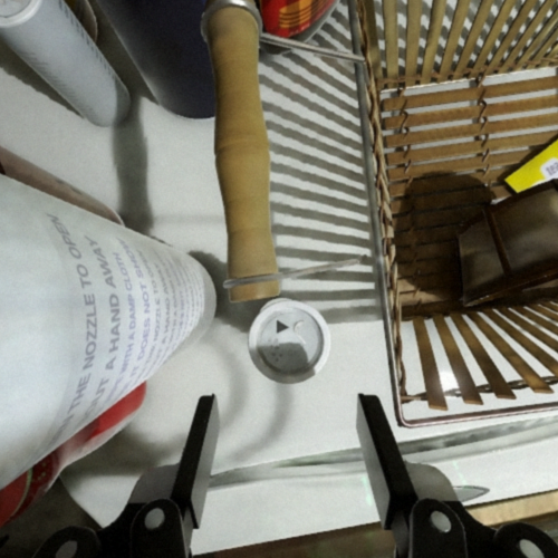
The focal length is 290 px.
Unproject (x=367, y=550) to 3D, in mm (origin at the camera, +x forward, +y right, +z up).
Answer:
(358, 115, -357)

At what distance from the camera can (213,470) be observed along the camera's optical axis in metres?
0.231

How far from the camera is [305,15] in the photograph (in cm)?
20.8

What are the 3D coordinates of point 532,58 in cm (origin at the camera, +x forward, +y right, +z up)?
(23.4, 19.3, 16.7)

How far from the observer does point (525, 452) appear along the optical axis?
261mm

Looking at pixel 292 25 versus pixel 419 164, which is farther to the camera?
pixel 419 164

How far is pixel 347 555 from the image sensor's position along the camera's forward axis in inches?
14.06

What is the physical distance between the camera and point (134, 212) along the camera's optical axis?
23.2 centimetres

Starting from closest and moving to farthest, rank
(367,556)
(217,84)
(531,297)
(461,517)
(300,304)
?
1. (461,517)
2. (217,84)
3. (300,304)
4. (531,297)
5. (367,556)

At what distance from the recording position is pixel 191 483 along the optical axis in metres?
0.079

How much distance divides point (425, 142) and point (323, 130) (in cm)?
8.1

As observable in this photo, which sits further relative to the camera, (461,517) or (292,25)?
(292,25)

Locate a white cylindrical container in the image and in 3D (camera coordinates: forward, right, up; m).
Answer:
(8,3), at (0.148, -0.135, 0.136)

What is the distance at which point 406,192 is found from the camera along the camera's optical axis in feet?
0.759

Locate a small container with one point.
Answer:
(284, 325)

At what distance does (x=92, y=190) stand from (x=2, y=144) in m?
0.081

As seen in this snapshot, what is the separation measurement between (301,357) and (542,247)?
0.144 meters

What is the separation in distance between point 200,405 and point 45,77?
0.222m

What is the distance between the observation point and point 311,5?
0.204 meters
